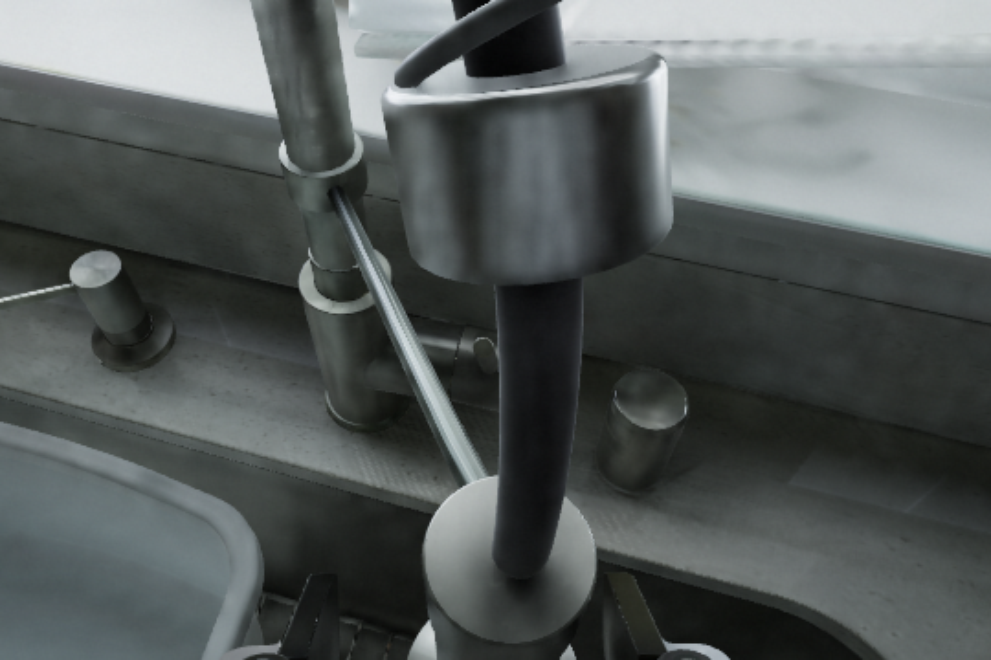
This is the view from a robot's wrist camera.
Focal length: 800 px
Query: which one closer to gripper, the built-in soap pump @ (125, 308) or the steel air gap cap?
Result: steel air gap cap
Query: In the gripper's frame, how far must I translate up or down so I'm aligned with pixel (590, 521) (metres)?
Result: 0.084 down
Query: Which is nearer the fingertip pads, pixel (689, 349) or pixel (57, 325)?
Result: pixel (689, 349)
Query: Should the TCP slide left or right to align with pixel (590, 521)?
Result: right
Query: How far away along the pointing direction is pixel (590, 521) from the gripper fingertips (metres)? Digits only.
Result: 0.244
